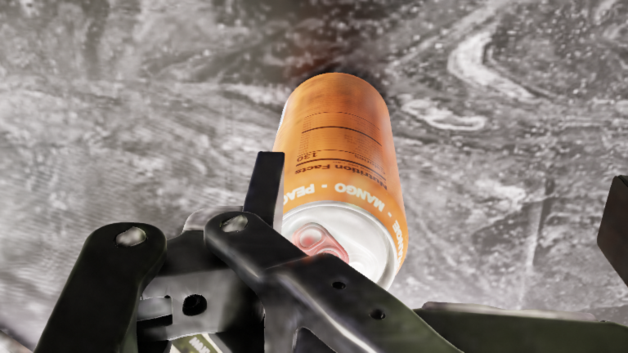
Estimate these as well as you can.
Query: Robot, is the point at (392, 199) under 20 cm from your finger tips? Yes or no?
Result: Yes.
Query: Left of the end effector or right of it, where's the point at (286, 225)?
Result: Left.
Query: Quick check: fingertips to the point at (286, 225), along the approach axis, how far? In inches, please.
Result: ~1.8 in.
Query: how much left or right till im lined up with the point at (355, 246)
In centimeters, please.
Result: Left: 2.1 cm.
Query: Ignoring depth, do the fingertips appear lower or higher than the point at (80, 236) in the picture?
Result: Higher.
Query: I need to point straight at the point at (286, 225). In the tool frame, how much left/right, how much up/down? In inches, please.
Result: Left: 1.9 in, down: 1.8 in.
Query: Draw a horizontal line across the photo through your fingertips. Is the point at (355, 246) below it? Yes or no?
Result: Yes.
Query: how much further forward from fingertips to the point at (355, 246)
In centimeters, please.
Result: ~4.5 cm.
